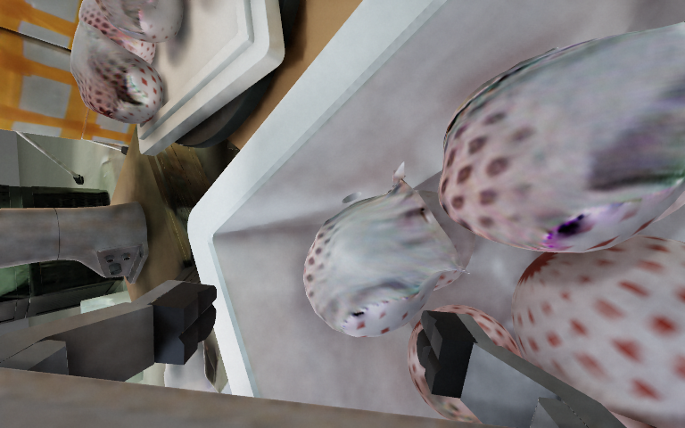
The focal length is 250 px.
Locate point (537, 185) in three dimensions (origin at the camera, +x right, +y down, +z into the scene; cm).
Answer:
(5.1, -0.7, 6.6)

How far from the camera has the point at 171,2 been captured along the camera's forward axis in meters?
0.29

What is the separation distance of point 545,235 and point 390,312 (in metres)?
0.06

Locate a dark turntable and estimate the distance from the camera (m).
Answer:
(224,126), 0.306 m

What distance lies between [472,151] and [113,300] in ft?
4.77

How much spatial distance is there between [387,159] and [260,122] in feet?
0.76

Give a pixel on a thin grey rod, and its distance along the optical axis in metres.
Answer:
(34,142), 1.242 metres

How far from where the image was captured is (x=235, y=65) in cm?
25.5

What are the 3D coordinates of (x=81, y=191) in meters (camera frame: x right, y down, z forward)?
(-1.281, -0.112, 1.237)

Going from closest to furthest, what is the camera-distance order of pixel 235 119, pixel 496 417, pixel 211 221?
pixel 496 417, pixel 211 221, pixel 235 119

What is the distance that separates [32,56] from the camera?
25.79 inches

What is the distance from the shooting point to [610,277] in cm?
9.4

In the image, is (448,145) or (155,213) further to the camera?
(155,213)

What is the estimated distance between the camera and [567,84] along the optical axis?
0.218 feet

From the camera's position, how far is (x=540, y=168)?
66 mm

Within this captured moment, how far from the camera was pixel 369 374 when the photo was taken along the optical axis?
0.477 ft

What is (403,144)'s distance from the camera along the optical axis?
11.6cm

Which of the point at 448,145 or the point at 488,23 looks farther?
the point at 448,145

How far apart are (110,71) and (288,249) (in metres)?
0.35
